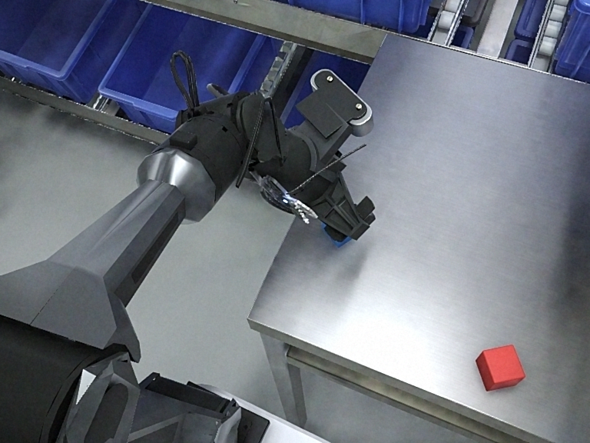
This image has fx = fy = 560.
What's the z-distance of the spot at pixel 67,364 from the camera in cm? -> The camera is 25.5 centimetres from the spot at pixel 67,364.
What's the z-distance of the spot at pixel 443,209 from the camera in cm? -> The camera is 75.8 centimetres from the spot at pixel 443,209.
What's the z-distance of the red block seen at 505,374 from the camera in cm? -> The camera is 60.7 centimetres from the red block seen at 505,374.
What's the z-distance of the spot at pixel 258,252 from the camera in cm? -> The camera is 162.8 centimetres from the spot at pixel 258,252.
